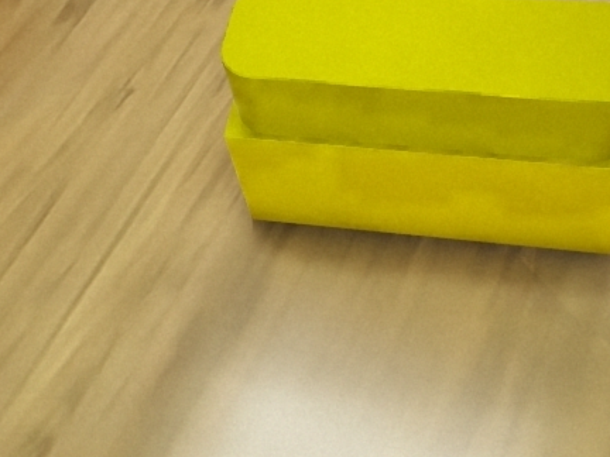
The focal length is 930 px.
Q1. Is point x=356, y=366 more distant from the camera than 0.1 m?
a) Yes
b) No
A1. a) Yes

Q2. depth check: point x=444, y=209 vs point x=420, y=65, which is farther
a) point x=420, y=65
b) point x=444, y=209
A2. b) point x=444, y=209

Q3. I'd like to know which is nearer the camera: the yellow block at x=383, y=69 or point x=185, y=202.
a) the yellow block at x=383, y=69
b) point x=185, y=202
A3. a) the yellow block at x=383, y=69

Q4. point x=288, y=122 further than 0.1 m from cam
a) No
b) Yes
A4. b) Yes

Q5. What's the depth to point x=377, y=456?
a) 0.324 m
b) 0.214 m
A5. b) 0.214 m

Q6. How far apart are point x=185, y=202 and the yellow block at x=383, y=69 in real space, point to point?
a) 0.082 m
b) 0.243 m
c) 0.141 m
d) 0.416 m
A6. a) 0.082 m

